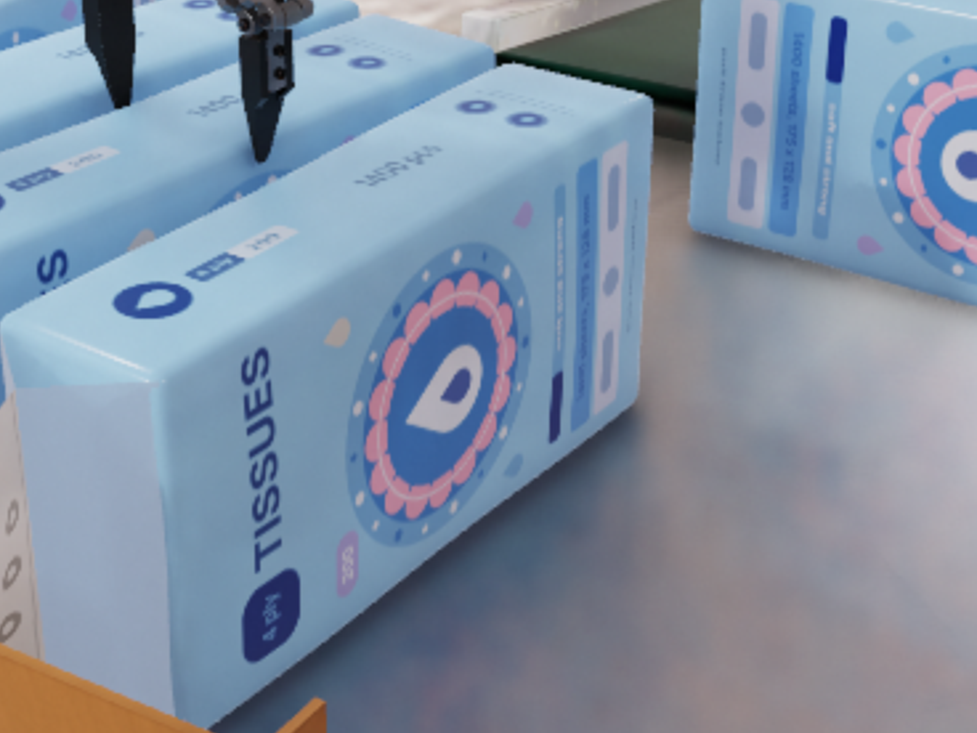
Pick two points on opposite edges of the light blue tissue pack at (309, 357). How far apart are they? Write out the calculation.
Actual size ~ 17.5 cm
Opposite edges: (231, 203), (416, 567)
Size in pixels = sqrt((416 - 231)**2 + (567 - 203)**2) = 408 px
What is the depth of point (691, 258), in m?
1.144
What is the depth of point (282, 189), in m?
0.835
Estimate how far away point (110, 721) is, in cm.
58.9
